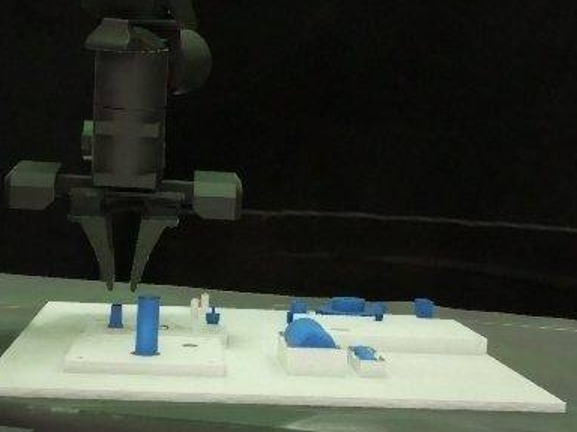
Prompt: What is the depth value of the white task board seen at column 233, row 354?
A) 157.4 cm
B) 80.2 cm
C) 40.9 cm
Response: B

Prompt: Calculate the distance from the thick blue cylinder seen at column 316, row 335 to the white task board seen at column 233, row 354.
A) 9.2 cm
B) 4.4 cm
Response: A

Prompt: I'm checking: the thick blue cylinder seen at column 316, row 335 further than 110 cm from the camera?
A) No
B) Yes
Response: A

